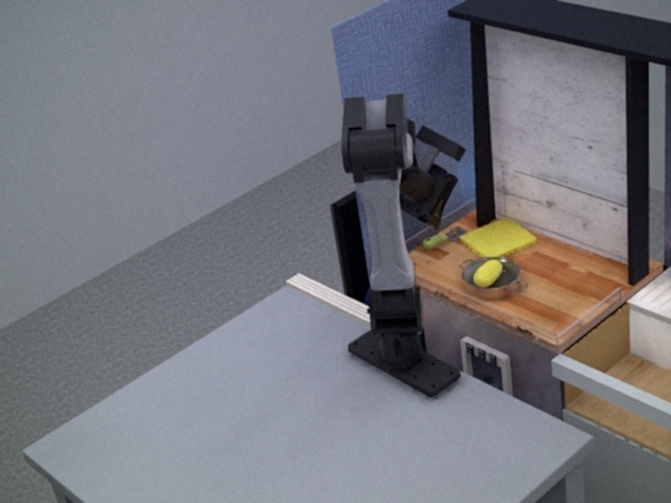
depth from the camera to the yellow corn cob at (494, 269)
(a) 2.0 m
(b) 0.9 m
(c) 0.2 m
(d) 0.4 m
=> a
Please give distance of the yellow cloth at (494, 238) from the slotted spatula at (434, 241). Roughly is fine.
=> 0.1 m
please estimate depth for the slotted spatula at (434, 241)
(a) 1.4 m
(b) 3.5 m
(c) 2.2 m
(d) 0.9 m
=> c
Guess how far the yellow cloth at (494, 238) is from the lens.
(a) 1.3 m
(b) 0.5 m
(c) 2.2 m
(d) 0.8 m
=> c
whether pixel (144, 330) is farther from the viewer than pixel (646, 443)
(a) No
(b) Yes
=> b
